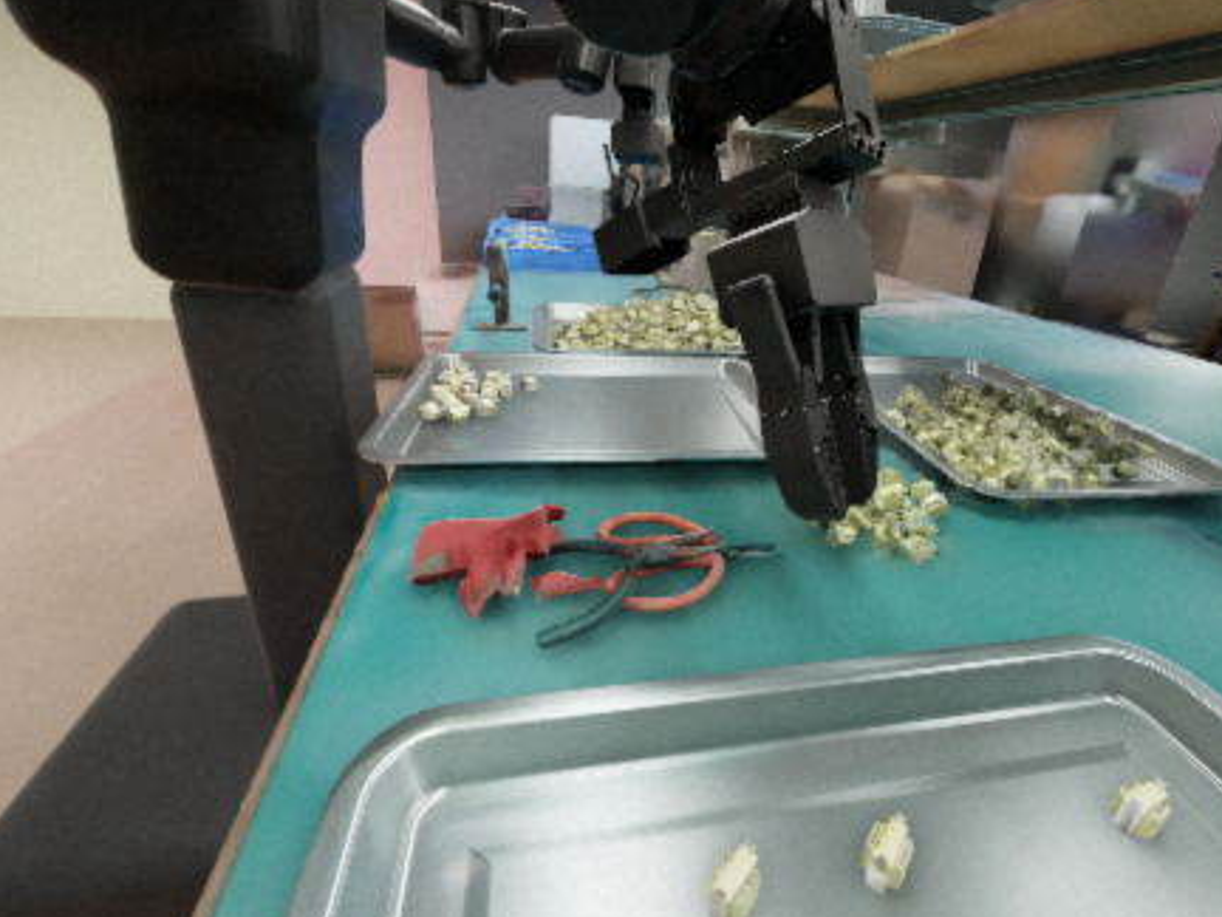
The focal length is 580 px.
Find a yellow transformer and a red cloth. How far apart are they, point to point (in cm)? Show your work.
Yellow transformer: at (736, 870), depth ≈ 18.5 cm
Red cloth: at (487, 541), depth ≈ 33.0 cm
Difference across the image ≈ 14.5 cm
Depth difference = 33.0 - 18.5 = 14.5 cm
Straight-line distance = sqrt(difference across the image^2 + depth difference^2) = sqrt(14.5^2 + 14.5^2) = 20.5 cm
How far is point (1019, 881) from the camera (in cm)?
20.1
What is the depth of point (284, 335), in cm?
57.7
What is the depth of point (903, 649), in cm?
30.6
